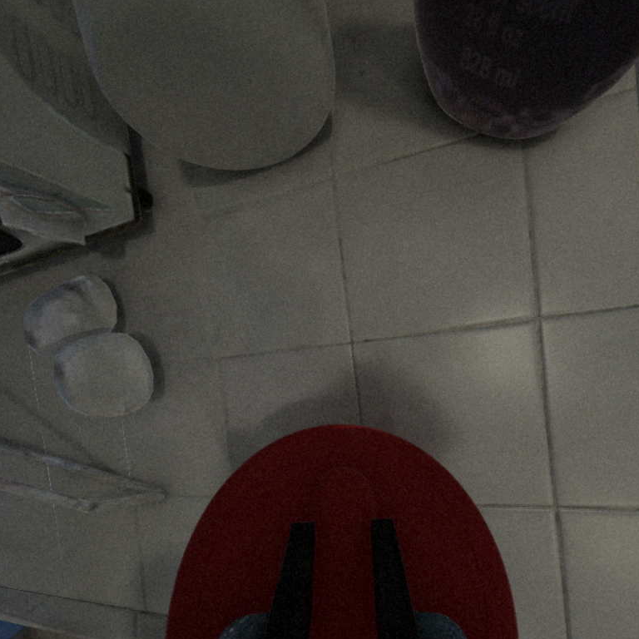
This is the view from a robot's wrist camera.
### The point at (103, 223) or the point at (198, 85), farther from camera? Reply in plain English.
Looks like the point at (103, 223).

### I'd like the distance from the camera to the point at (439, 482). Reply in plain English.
Its depth is about 10.5 cm.

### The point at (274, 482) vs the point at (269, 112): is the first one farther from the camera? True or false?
False.

